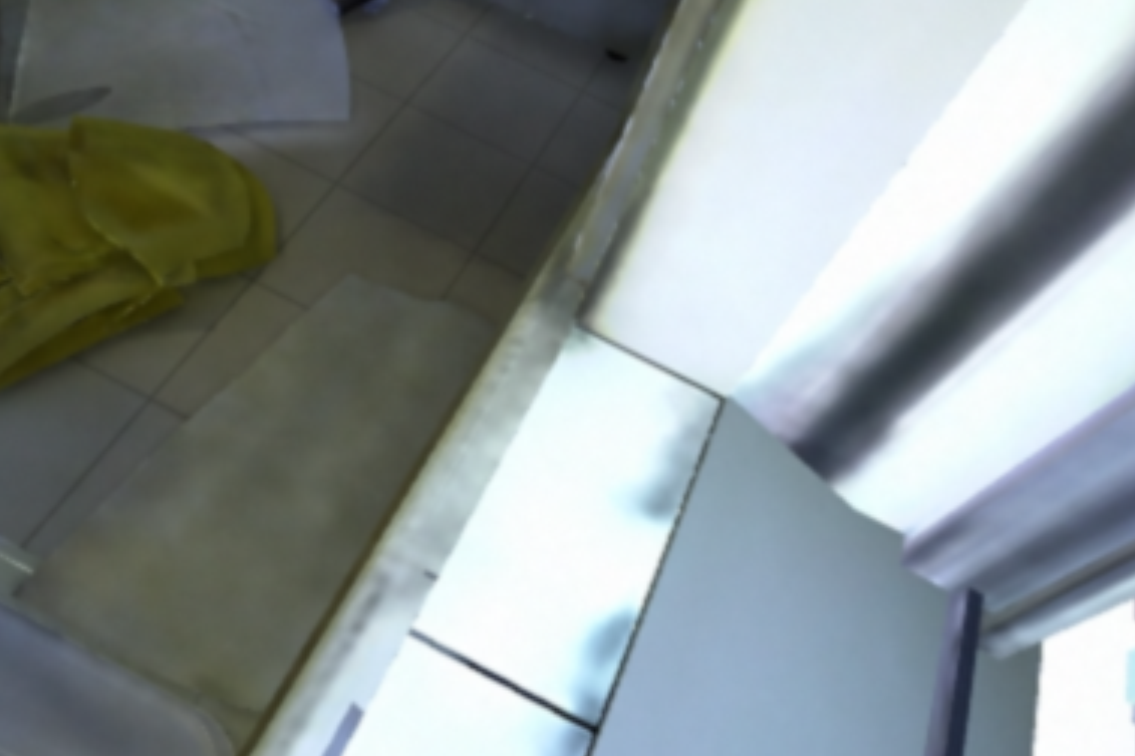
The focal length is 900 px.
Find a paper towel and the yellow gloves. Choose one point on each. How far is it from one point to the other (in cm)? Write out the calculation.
Paper towel: pixel (164, 61), depth ≈ 63.7 cm
Yellow gloves: pixel (58, 227), depth ≈ 50.5 cm
Gap across the image ≈ 15.4 cm
Depth gap = 63.7 - 50.5 = 13.2 cm
Total distance = sqrt(gap across the image^2 + depth gap^2) = sqrt(15.4^2 + 13.2^2) = 20.3 cm
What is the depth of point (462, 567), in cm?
20.0
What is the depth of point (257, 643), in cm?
45.6
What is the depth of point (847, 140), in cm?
17.6
